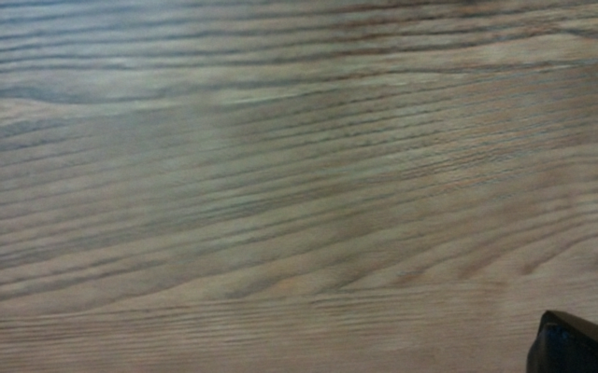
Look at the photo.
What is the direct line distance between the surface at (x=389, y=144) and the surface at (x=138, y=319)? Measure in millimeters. Best guess: 164 mm.
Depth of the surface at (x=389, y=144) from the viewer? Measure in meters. Roughly 0.269 m.
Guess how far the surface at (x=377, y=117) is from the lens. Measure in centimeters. 26.0 cm.
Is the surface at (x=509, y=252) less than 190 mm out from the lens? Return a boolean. false
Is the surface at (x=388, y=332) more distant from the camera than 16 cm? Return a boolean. true
